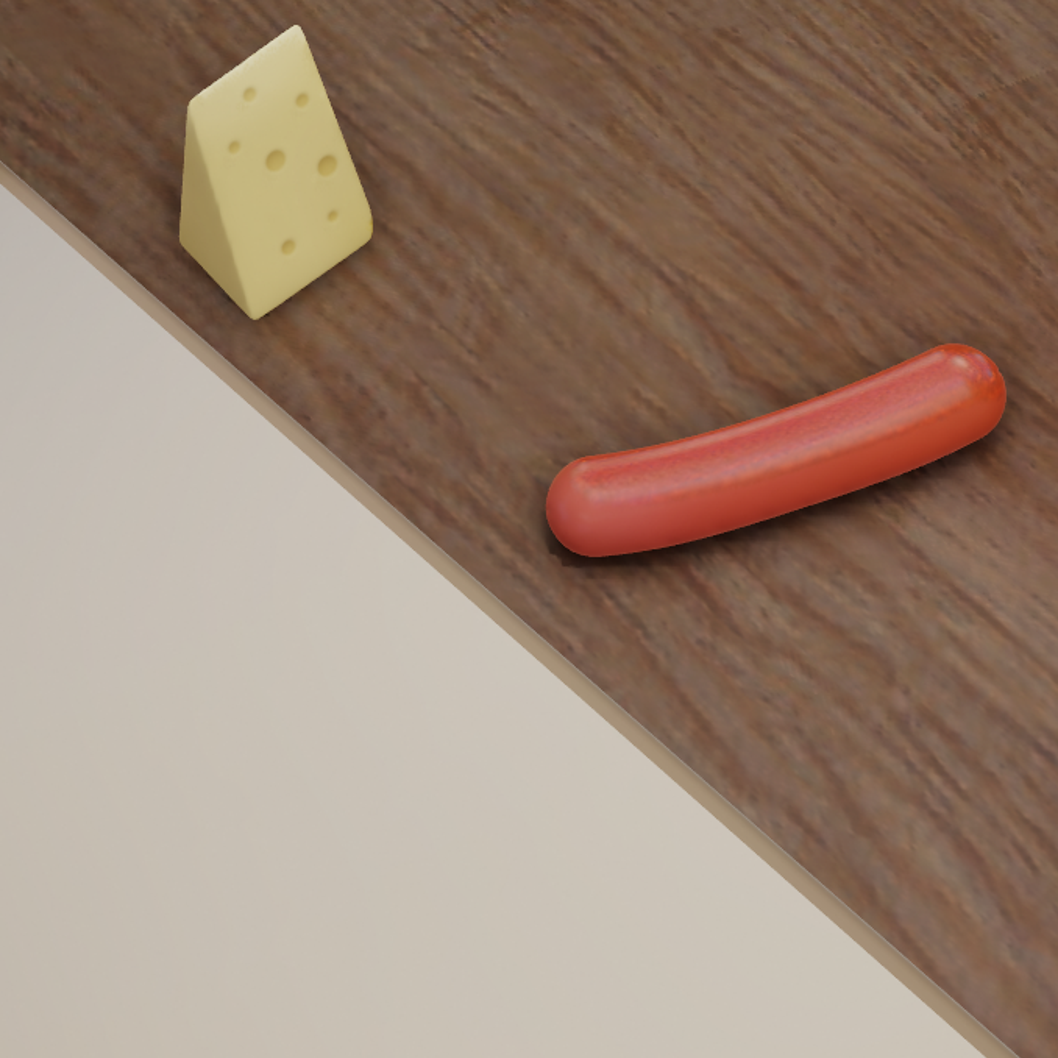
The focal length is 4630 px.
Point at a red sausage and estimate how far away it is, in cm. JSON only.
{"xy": [715, 497], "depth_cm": 111.5}
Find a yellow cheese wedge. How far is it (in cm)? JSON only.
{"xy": [284, 172], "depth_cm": 116.4}
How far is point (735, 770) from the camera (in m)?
1.100
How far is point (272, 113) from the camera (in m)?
1.154
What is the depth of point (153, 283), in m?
1.188
